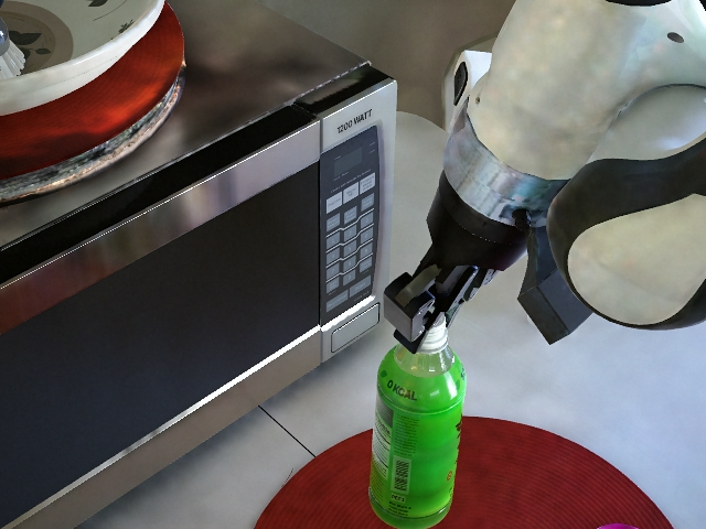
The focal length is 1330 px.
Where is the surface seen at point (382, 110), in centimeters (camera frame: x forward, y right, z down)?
(112.4, 2.5, -13.0)

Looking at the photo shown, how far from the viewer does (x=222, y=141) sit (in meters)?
1.04

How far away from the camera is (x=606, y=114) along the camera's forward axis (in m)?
0.74

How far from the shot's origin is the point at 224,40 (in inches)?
45.44

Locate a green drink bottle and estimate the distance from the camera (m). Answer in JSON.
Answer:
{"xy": [419, 413], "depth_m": 0.975}

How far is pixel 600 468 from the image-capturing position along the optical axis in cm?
117.7

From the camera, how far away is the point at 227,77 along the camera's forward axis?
1.11 metres

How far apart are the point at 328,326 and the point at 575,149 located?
50.0 centimetres

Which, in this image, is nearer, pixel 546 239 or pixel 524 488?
pixel 546 239

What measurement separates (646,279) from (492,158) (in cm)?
15.2

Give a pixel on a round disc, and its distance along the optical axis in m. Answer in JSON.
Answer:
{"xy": [131, 147], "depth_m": 1.020}

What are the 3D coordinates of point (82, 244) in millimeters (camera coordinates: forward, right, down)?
(943, -192, -14)

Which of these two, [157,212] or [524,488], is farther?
[524,488]

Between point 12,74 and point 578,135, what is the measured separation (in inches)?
20.01

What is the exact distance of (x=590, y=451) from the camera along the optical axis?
119.3cm

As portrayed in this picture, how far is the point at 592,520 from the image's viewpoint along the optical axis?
113.2cm

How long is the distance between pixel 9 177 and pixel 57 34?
18.6 centimetres

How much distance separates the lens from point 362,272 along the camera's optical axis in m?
1.23

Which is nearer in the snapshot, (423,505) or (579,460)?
(423,505)
